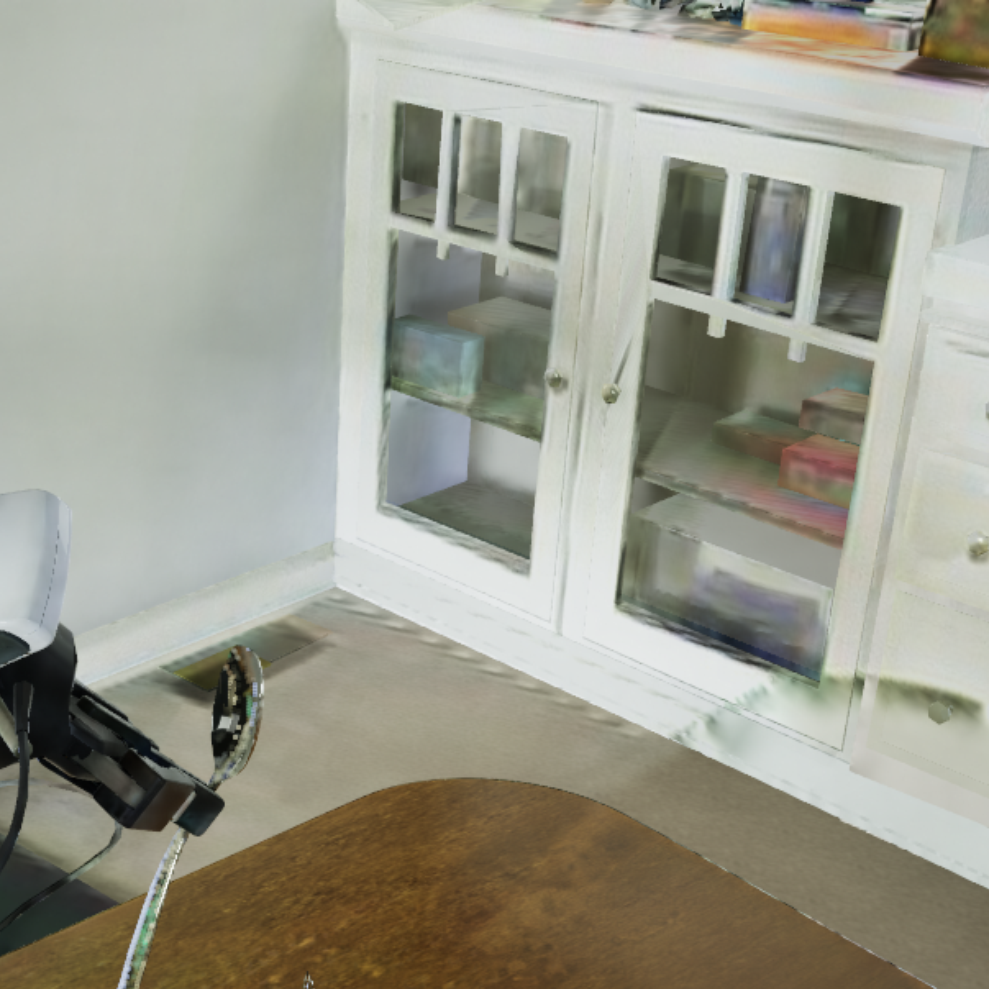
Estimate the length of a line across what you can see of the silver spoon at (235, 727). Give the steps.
Physical size ≈ 6.4 cm
Edge pixels: (229, 778), (245, 646)
Size in pixels = √((245 - 229)² + (778 - 646)²) = 133 px
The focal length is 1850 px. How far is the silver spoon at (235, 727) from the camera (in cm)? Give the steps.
Depth = focal length · physical size / size in pixels = 1850 · 6.4 / 133 = 89.0 cm
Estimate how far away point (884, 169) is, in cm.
245.9
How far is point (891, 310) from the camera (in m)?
2.51
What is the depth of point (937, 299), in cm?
245.2
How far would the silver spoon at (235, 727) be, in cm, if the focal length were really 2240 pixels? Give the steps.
Depth = focal length · physical size / size in pixels = 2240 · 6.4 / 133 = 107.8 cm
